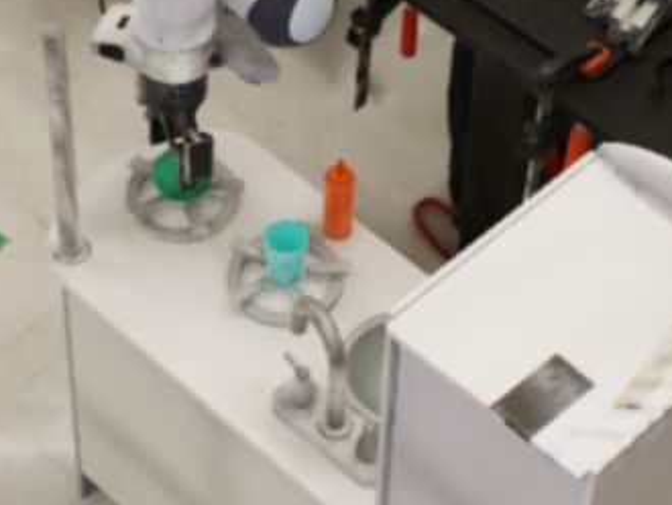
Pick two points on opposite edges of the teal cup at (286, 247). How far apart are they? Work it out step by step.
Actual size ≈ 7.7 cm
Edge pixels: (286, 220), (286, 289)
Size in the image = 289 - 220 = 69 px
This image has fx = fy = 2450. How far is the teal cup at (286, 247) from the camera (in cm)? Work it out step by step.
Depth = focal length × actual size / size in the image = 2450 × 7.7 / 69 = 273.4 cm
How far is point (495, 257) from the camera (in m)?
2.312
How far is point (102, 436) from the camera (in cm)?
292.7
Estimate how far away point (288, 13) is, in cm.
254.0
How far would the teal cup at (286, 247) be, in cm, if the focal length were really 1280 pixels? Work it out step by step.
Depth = focal length × actual size / size in the image = 1280 × 7.7 / 69 = 142.8 cm
